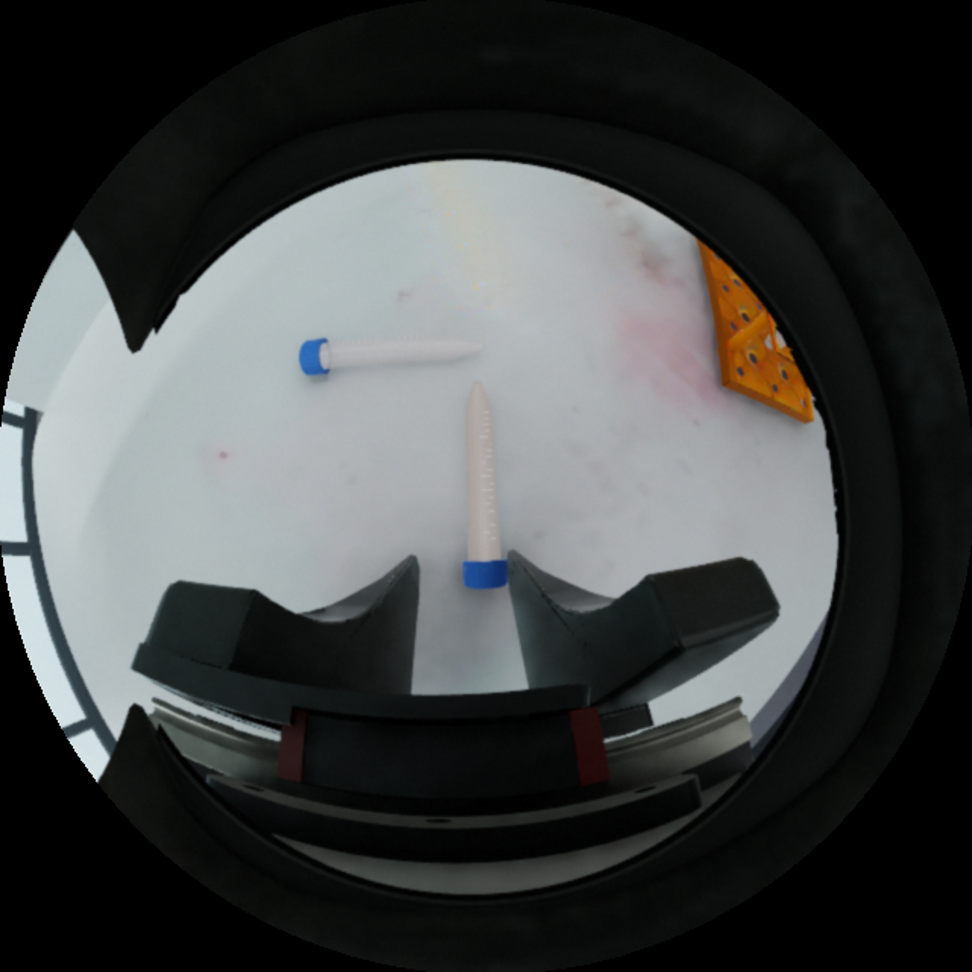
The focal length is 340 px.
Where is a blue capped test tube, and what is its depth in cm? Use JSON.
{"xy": [476, 459], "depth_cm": 15.7}
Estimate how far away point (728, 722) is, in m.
0.026
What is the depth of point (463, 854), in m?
0.015
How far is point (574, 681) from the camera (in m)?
0.061
